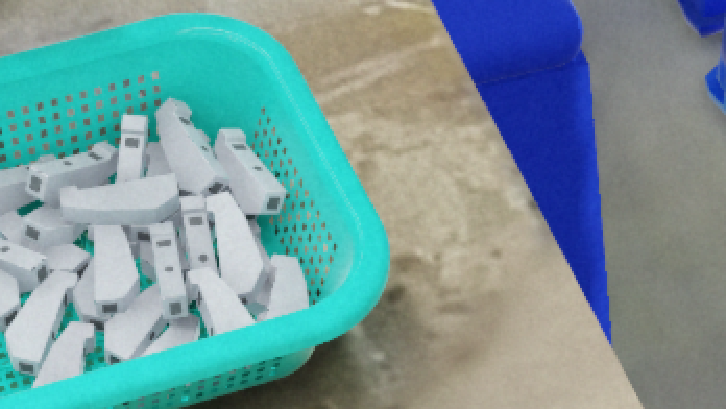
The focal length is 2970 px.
- estimated depth of pixel (x=207, y=234) (inches): 41.0
- distant one of pixel (x=326, y=130), pixel (x=706, y=289): pixel (x=706, y=289)
- depth at pixel (x=626, y=257) (inches): 79.8
- depth at pixel (x=195, y=153) (inches): 41.4
- depth at pixel (x=291, y=136) (inches): 40.8
- pixel (x=384, y=193) range from camera (inches): 42.6
- distance pixel (x=384, y=193) to pixel (x=207, y=234) (inches): 3.0
